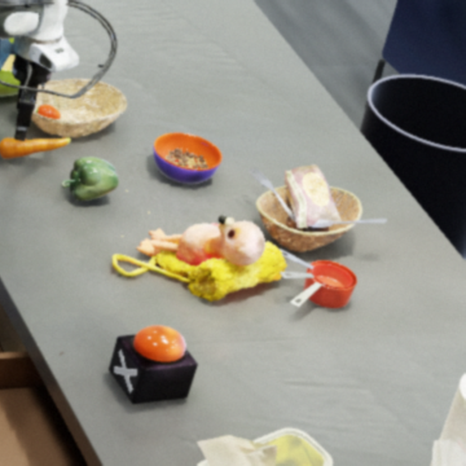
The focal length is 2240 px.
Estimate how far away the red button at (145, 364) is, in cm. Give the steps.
Real size ~ 15.0 cm
Edges: (108, 368), (194, 359)
Apparent size = sqrt((194 - 108)**2 + (368 - 359)**2) = 86 px
Distance from the camera = focal length * real size / apparent size = 2240 * 15.0 / 86 = 390.7 cm
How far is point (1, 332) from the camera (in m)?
4.070
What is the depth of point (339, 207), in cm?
432.7
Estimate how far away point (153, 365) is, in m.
3.715
